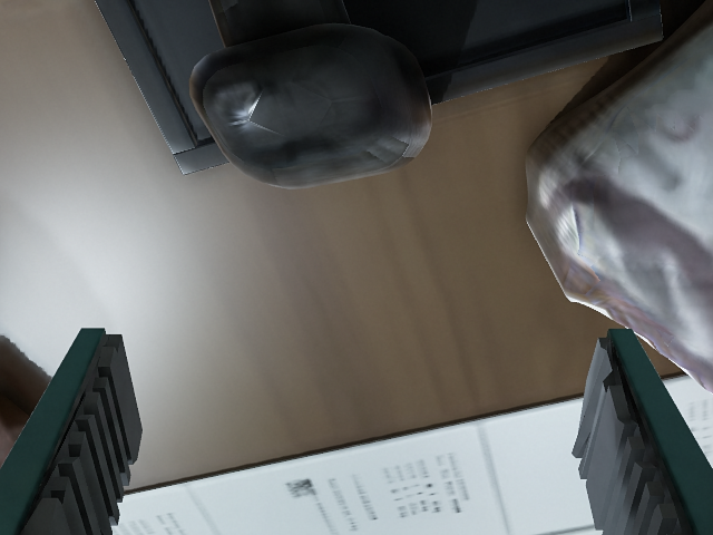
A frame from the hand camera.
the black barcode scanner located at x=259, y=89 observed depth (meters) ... 0.180
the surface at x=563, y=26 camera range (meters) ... 0.254
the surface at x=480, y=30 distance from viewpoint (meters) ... 0.255
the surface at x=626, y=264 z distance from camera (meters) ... 0.245
